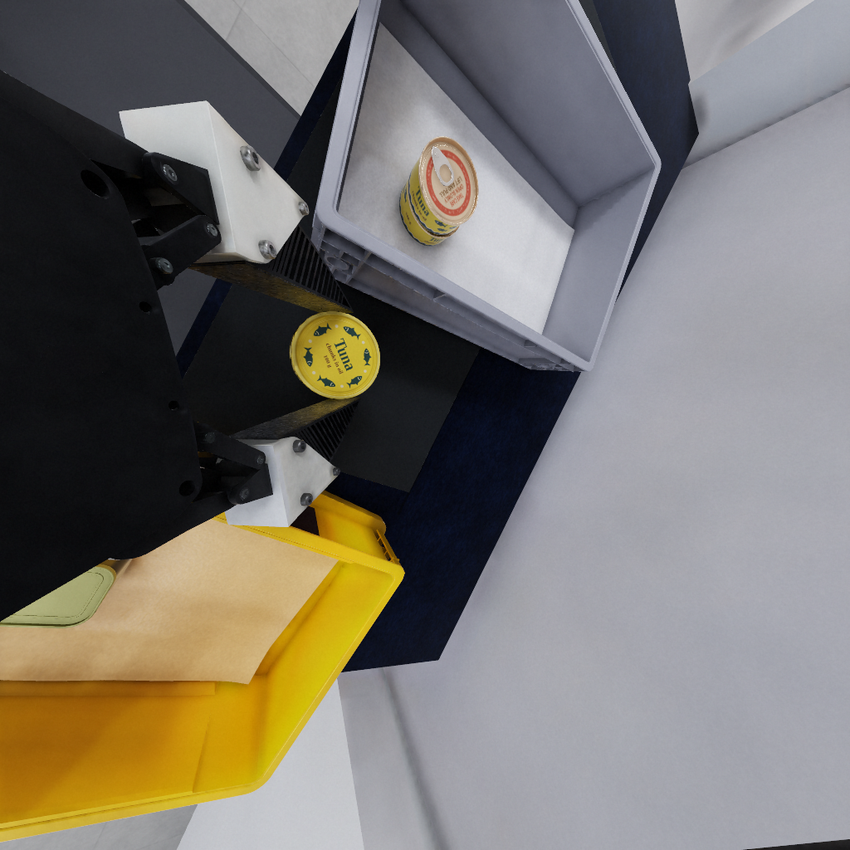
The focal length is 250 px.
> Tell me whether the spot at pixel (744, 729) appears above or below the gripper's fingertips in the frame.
In the frame, the spot at pixel (744, 729) is below the gripper's fingertips.
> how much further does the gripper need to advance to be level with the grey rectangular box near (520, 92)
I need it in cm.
17.1 cm along the approach axis.
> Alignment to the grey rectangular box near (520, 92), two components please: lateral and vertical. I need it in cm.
Shift 17.5 cm to the right and 31.0 cm up.
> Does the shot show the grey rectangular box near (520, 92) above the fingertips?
Yes.
